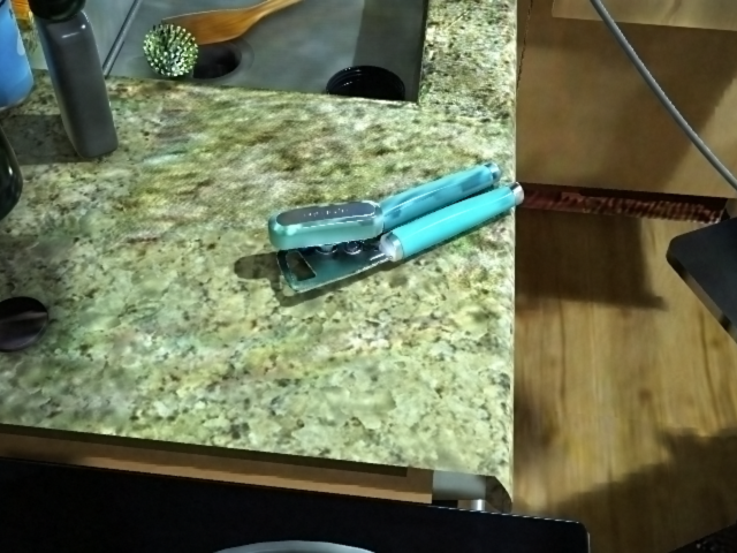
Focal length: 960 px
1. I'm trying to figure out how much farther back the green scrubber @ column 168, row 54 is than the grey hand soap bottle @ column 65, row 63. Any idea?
41.3 cm.
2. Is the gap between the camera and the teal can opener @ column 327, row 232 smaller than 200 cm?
Yes.
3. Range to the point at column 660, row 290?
187.5 cm.
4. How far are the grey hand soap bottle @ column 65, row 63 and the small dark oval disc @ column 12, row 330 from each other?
21.5 cm.
